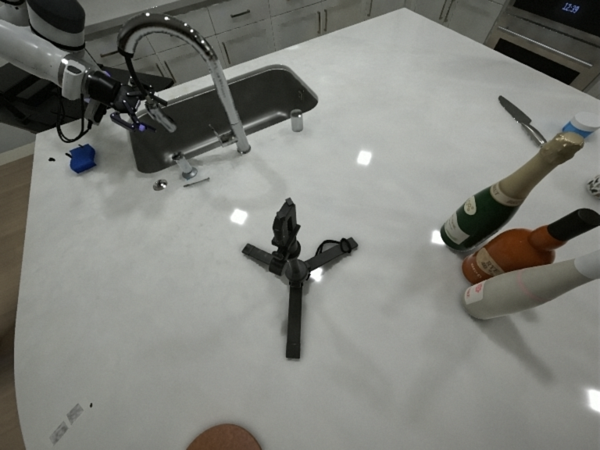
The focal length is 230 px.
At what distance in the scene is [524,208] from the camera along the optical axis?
0.624 metres

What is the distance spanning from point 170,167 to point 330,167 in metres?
0.551

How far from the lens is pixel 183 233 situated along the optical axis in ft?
2.181

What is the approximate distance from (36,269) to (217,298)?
0.544 m

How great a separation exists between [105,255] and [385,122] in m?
0.990

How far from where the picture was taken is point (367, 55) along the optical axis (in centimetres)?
106.4

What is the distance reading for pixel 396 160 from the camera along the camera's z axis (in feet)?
2.430

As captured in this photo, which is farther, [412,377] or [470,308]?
[470,308]

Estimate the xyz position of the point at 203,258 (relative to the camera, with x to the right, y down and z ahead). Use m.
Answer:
(-0.261, 0.090, 0.623)

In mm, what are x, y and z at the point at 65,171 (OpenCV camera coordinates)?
(-848, -193, 831)

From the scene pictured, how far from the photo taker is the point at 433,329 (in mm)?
500

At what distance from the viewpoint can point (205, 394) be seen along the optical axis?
472 mm

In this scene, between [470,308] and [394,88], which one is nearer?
[470,308]

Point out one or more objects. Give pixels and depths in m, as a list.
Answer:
- faucet (176,26): 0.492 m
- green champagne bottle (477,223): 0.478 m
- pale tall bottle (487,305): 0.443 m
- grey knife (512,108): 0.815 m
- black tripod stand (279,263): 0.373 m

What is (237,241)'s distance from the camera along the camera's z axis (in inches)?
25.22

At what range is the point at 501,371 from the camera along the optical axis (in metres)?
0.455

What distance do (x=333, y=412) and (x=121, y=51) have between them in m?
0.888

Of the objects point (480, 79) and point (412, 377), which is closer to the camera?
point (412, 377)
